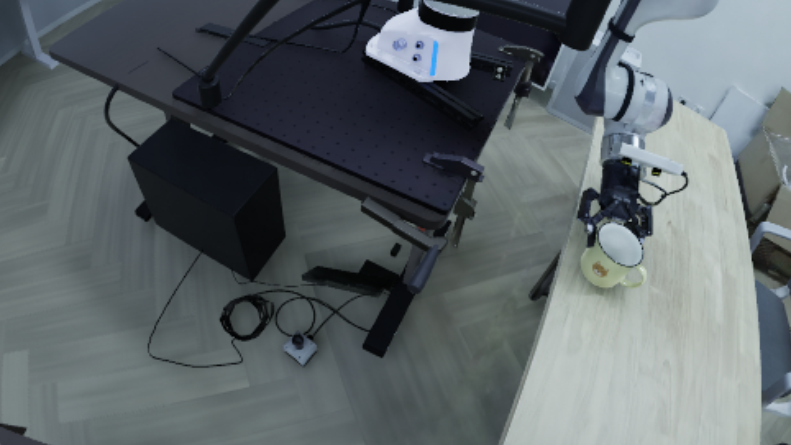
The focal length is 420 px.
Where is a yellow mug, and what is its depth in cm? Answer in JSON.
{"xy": [598, 261], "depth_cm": 70.6}
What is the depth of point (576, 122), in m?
2.299
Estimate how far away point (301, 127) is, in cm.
69.0
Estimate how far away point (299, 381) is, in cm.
115.3
